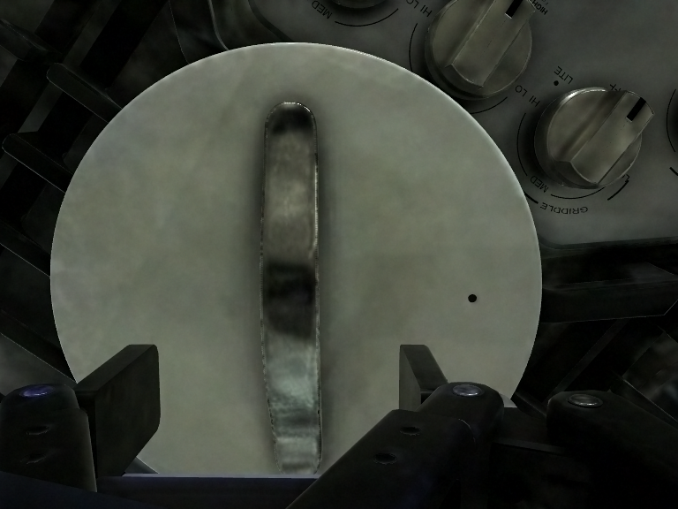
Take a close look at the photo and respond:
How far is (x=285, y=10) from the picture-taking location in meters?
0.272

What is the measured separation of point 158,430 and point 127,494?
0.679 ft

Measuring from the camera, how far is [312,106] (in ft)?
0.795

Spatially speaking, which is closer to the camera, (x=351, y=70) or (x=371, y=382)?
(x=351, y=70)

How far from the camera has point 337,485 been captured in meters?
0.068

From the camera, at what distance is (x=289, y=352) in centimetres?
23.4

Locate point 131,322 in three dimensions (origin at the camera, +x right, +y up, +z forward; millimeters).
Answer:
(-86, -28, 262)

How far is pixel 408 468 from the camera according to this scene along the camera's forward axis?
0.235ft

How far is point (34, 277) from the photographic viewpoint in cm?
33.4

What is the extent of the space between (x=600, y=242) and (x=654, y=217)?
27mm

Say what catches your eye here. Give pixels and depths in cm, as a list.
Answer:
- stove knob (478, 58): 24.1 cm
- hob grate (69, 117): 28.1 cm

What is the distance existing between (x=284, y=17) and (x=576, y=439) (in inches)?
8.90

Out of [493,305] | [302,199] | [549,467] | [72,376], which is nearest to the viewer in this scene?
[549,467]

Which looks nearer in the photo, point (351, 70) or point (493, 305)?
point (351, 70)

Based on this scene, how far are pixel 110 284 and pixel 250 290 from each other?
0.187 feet

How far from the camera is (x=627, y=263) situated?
1.003 feet

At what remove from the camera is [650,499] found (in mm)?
82

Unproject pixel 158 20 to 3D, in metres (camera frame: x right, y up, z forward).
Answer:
(-0.087, 0.112, 0.305)
